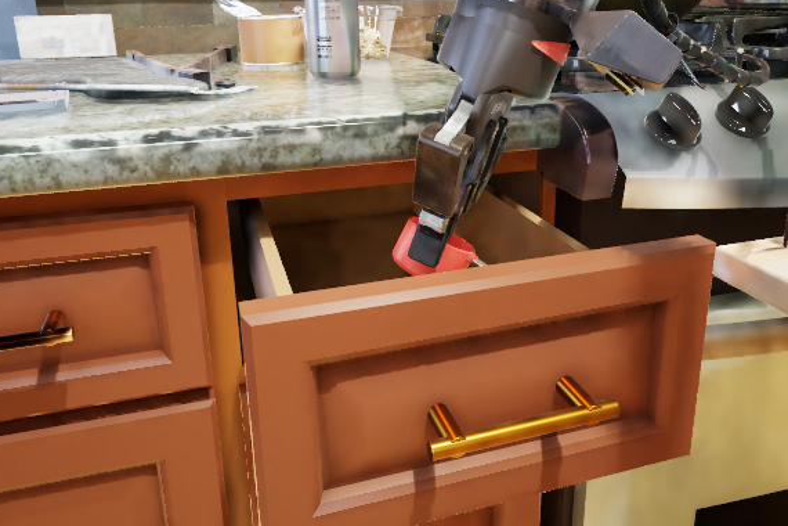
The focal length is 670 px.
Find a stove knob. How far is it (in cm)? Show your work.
Pixel: (683, 133)
Endpoints: (656, 106), (696, 146)
Span in pixels = √((696 − 656)² + (146 − 106)²) = 57 px
True span ≈ 4.6 cm
Distance = focal length × true span / span in pixels = 670 × 4.6 / 57 = 54.1 cm
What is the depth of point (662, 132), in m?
0.539
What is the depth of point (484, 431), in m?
0.348
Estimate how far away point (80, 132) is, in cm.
44.9
